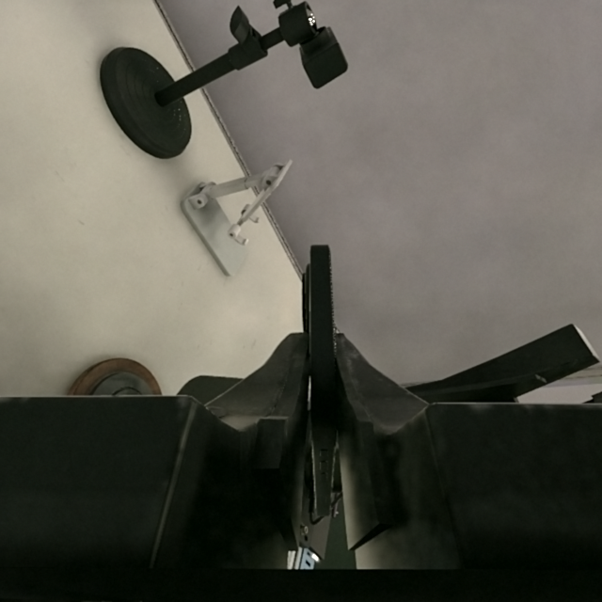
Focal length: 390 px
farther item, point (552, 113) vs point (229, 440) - Point (552, 113).
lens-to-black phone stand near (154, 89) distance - 42.3 centimeters.
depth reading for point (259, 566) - 6.7 centimeters.
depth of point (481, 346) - 79.5 centimeters.
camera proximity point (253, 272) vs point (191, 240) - Point (191, 240).
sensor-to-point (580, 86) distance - 47.8 centimeters.
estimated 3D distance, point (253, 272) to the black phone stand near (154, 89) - 25.6 centimeters.
